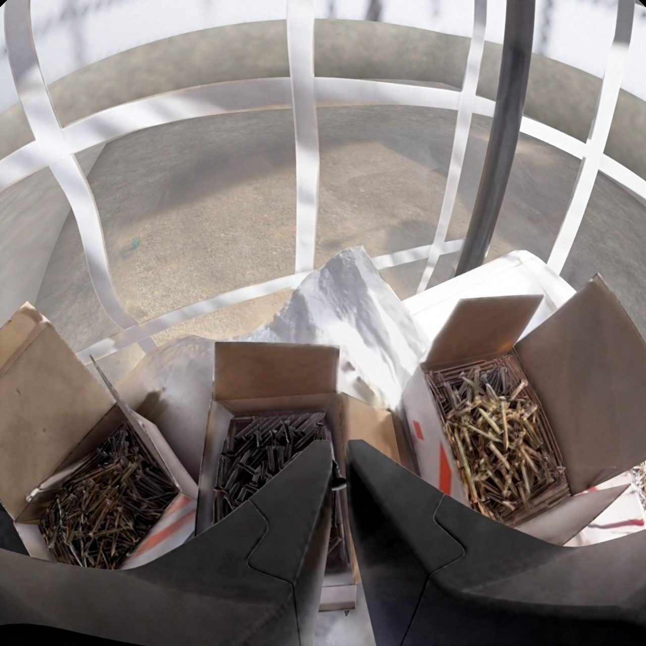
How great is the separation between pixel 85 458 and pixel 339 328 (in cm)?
22.3

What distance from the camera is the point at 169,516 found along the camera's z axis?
0.13 m

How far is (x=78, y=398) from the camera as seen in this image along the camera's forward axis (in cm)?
15.7

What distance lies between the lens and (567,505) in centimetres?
11.8

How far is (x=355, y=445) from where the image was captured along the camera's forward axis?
6.7cm

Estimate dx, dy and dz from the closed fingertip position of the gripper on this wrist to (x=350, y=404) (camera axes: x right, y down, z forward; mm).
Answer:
(13, 13, 105)

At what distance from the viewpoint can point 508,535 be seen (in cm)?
2.6

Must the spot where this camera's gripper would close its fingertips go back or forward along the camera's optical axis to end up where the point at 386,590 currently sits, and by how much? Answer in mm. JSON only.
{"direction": "back", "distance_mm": 41}

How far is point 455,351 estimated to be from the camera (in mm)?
181

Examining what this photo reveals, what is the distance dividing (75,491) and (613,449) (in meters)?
0.33

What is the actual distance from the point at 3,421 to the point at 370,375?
282 millimetres

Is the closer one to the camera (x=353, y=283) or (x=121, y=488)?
(x=121, y=488)

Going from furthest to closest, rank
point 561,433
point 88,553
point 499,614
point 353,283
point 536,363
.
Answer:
point 353,283 > point 536,363 > point 561,433 > point 88,553 > point 499,614

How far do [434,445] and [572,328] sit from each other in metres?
0.12

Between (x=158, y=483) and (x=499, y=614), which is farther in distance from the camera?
(x=158, y=483)

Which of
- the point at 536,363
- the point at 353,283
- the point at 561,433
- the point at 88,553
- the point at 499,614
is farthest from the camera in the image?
the point at 353,283

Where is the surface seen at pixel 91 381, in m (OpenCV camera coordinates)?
(-0.155, 0.039, 0.166)

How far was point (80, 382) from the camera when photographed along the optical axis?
161 mm

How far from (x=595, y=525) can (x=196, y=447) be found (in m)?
0.30

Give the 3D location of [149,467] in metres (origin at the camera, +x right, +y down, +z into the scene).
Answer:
(-0.104, 0.086, 0.152)

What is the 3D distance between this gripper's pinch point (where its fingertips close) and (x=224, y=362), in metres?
0.10

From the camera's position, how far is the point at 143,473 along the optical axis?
0.482 feet

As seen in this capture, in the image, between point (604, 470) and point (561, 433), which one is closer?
point (604, 470)

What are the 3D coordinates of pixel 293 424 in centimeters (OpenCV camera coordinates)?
(-1.9, 6.8, 20.0)

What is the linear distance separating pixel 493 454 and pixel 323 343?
0.16 meters

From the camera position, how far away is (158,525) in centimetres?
12.5

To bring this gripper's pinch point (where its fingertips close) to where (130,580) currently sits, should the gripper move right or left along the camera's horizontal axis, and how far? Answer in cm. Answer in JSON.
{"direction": "left", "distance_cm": 2.0}
